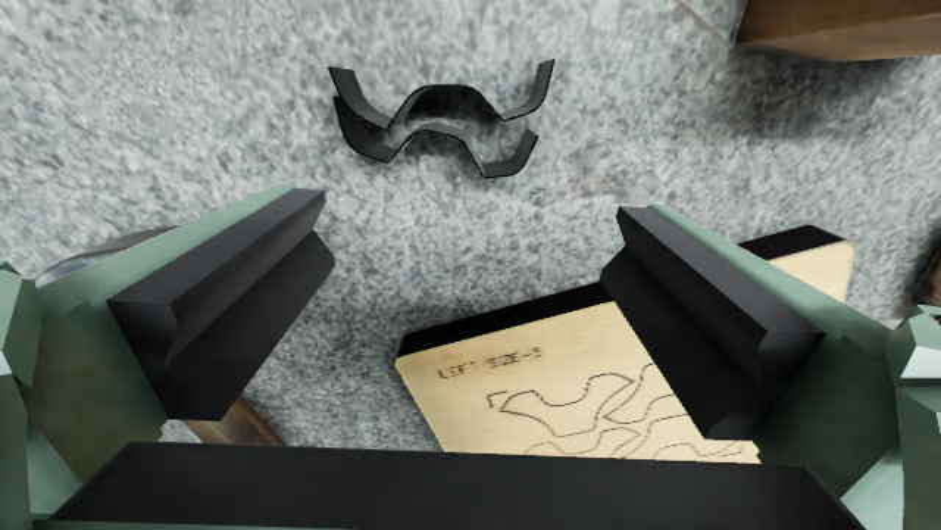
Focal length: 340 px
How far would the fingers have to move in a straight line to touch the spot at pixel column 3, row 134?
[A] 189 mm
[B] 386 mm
A
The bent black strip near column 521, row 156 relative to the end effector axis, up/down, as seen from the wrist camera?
up by 12 mm
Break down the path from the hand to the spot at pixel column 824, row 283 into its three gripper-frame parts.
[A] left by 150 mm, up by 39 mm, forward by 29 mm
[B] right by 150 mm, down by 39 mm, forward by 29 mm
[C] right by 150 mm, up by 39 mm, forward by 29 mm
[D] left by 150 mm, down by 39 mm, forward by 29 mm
B
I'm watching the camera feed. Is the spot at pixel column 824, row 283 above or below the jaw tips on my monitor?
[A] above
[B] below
B
